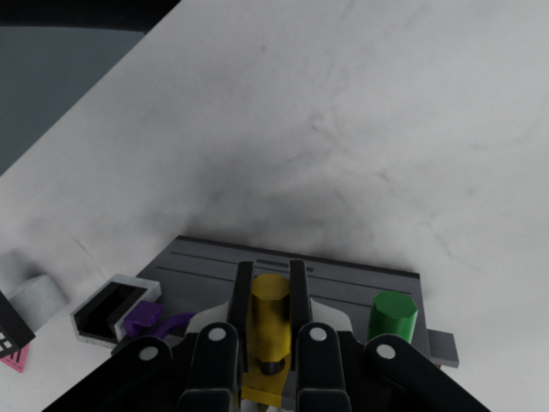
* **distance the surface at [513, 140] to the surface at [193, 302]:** 18.1 centimeters
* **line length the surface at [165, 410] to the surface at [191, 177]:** 15.7 centimeters
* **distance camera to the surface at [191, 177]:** 24.0 centimeters
